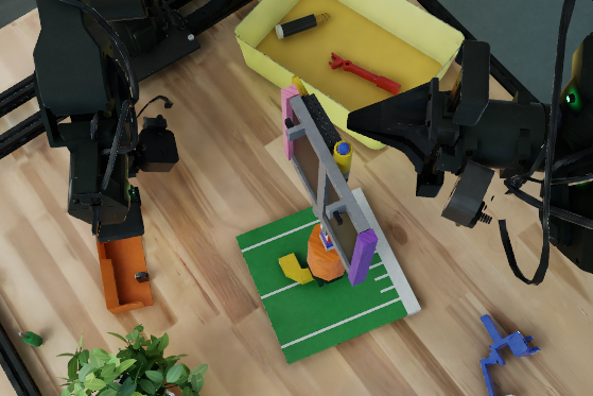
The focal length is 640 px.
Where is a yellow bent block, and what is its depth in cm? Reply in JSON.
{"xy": [296, 274], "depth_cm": 76.2}
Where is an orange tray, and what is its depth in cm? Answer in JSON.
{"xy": [128, 271], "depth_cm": 80.7}
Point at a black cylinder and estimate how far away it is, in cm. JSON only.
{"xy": [302, 21], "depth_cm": 89.7}
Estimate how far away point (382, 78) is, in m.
0.859
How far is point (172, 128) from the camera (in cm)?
87.5
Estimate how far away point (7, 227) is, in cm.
84.0
